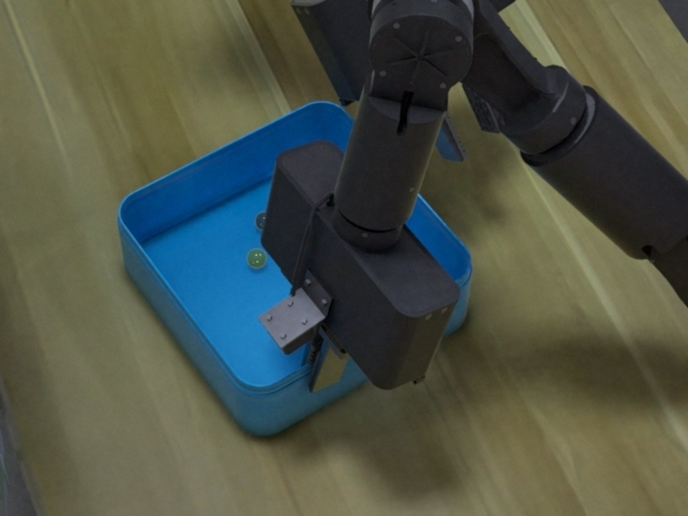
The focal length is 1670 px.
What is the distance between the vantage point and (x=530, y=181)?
1.269m

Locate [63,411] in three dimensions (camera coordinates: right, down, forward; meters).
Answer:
(-0.192, 0.105, 1.145)

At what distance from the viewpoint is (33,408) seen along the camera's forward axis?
114.6 centimetres

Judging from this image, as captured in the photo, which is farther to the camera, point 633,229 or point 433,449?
point 433,449

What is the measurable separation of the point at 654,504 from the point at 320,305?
0.269 metres

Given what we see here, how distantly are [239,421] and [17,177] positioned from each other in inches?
10.95

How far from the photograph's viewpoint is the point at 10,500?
1.927 meters

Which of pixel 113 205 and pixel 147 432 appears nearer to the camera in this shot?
pixel 147 432

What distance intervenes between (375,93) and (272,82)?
410mm

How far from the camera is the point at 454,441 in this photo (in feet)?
3.728

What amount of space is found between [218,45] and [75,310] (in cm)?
27.4

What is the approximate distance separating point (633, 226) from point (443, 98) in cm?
16.5

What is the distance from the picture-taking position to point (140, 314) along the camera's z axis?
119.3 centimetres

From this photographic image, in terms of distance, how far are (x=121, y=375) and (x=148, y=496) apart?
9.8cm

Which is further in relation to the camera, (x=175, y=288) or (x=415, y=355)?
(x=175, y=288)

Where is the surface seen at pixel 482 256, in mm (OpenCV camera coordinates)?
(101, -1, 1227)

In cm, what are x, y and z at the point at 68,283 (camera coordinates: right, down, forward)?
(-19.9, 1.8, 120.8)

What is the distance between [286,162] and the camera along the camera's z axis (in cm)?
103.3

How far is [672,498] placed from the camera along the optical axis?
1.114m

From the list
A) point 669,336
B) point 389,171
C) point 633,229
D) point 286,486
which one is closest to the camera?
point 389,171

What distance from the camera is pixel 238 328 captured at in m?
1.185

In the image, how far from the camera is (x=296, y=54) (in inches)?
52.79

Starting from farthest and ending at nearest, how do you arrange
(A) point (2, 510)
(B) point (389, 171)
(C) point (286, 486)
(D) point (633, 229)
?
(A) point (2, 510), (C) point (286, 486), (D) point (633, 229), (B) point (389, 171)
